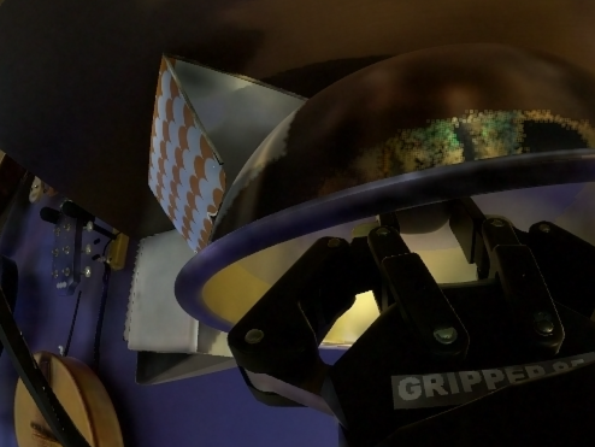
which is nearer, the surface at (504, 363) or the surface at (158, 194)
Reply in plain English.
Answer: Should be the surface at (504, 363).
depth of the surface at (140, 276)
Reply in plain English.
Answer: Looks like 23.2 cm.
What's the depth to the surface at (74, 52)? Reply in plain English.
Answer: The camera is 9.9 cm from the surface at (74, 52).
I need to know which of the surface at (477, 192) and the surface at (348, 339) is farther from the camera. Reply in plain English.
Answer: My answer is the surface at (348, 339).
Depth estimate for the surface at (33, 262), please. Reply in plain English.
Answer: Close to 79.7 cm.
